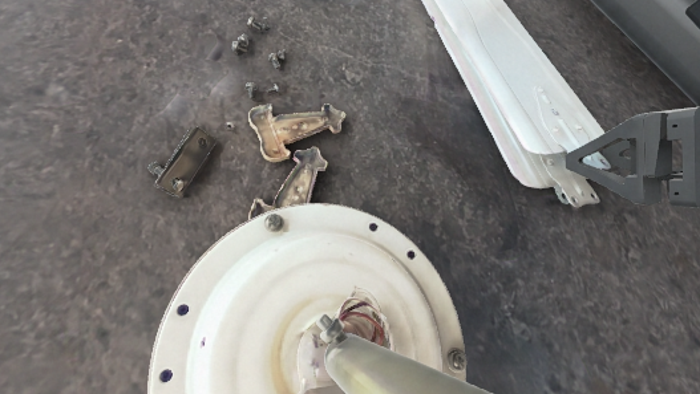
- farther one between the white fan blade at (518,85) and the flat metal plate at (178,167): the white fan blade
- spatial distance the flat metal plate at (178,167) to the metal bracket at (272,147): 79 mm
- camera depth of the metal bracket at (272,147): 277 mm
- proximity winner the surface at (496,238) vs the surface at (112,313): the surface at (112,313)
